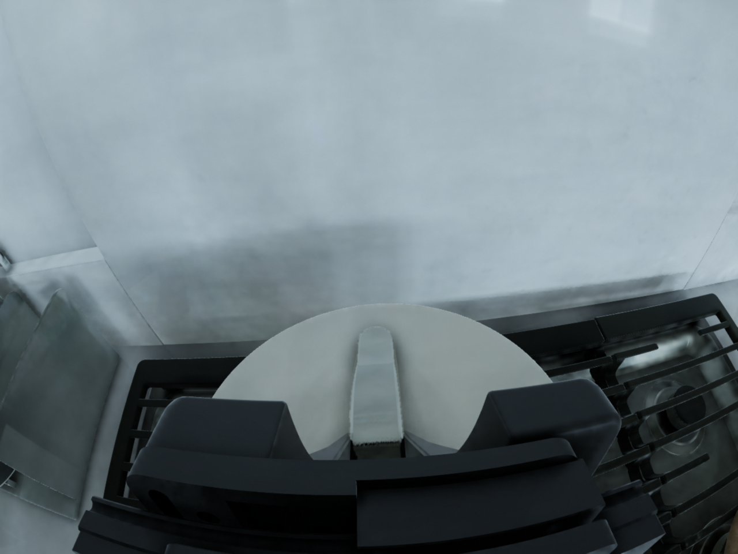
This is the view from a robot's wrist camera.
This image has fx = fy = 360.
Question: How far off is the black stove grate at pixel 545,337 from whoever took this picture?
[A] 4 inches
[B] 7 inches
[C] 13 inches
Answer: C

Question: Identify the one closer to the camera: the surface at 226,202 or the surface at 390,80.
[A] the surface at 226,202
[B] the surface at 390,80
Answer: B

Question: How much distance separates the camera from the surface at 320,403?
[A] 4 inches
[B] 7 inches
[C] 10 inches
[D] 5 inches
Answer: B

